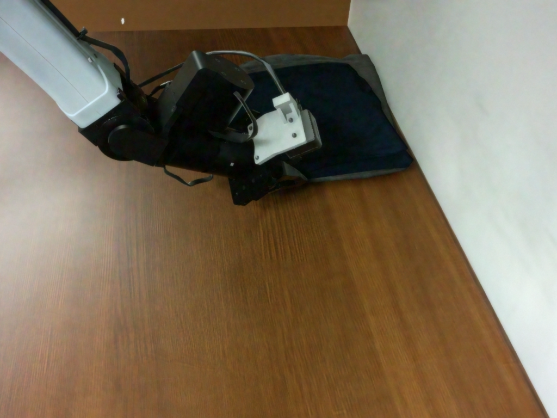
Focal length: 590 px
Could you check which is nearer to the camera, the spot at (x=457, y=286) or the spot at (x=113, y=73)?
The spot at (x=113, y=73).
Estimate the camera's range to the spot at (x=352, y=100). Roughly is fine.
~36 inches.
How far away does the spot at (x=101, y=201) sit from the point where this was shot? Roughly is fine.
~30 inches.
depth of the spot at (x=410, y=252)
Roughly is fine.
~28 inches.
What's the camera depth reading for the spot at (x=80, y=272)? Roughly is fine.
~26 inches.
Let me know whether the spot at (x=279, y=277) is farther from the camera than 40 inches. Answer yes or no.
No.
